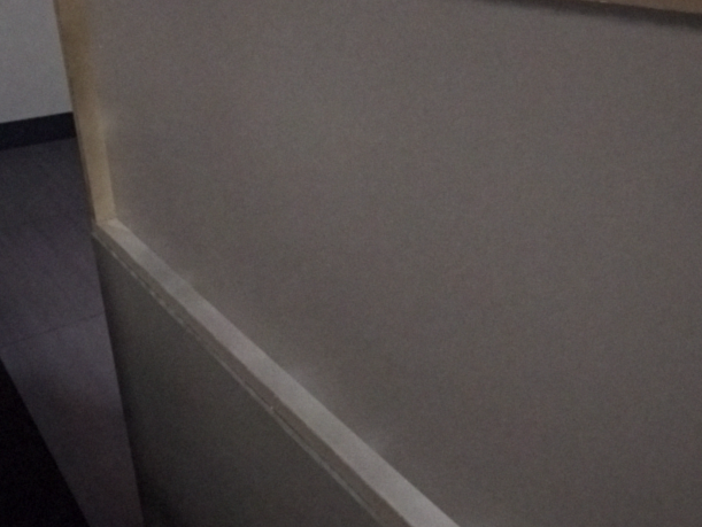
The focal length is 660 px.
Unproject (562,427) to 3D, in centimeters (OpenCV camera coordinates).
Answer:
(8.2, 6.4, 26.0)

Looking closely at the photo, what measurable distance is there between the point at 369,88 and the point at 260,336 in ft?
0.740

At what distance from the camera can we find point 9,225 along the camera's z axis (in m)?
1.893

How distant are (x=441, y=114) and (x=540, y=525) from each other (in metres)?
0.180

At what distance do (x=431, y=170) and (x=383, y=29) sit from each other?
0.062 metres

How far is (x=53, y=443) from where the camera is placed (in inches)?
45.13

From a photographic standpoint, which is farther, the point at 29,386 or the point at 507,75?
the point at 29,386

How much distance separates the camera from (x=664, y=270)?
0.670ft

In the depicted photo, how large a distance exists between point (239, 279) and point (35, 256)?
1.479m

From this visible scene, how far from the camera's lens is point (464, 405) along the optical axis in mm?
304

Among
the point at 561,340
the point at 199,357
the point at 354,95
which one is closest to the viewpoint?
the point at 561,340

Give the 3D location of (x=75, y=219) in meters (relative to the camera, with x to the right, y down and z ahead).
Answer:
(-0.809, -0.129, 1.933)

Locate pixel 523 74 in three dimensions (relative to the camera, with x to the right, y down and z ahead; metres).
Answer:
(0.058, -0.064, 0.222)

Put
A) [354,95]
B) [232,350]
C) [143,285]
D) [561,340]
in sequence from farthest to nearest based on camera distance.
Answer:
[143,285] > [232,350] > [354,95] > [561,340]

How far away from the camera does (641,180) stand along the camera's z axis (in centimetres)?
20.1

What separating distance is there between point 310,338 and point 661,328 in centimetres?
22.8

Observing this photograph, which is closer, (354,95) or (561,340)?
(561,340)

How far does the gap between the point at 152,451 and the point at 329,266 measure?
0.446 m

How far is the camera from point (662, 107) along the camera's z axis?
0.618 feet

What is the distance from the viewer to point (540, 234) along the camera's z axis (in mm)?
238

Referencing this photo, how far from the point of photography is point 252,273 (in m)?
0.441

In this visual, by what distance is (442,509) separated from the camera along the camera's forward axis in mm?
345

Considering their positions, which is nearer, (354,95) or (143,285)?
(354,95)
